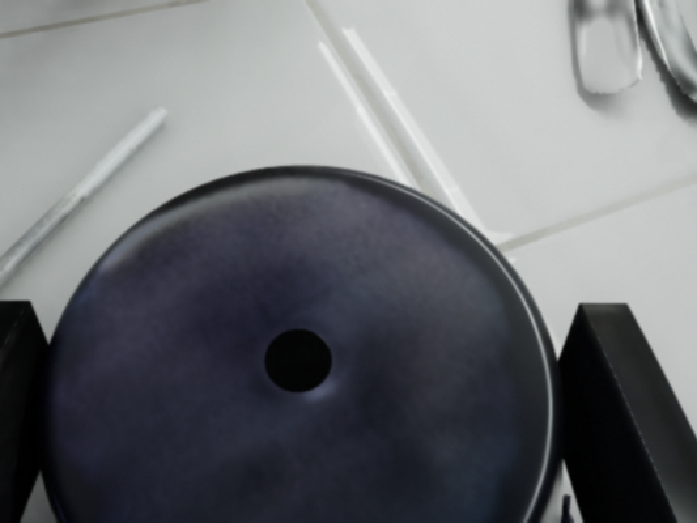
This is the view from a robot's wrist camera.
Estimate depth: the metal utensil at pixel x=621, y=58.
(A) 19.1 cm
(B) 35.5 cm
(A)
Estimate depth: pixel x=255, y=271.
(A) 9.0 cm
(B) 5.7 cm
(A)
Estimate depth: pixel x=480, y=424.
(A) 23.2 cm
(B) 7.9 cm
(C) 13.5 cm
(B)
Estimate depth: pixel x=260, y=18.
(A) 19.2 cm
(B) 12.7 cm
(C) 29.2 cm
(A)
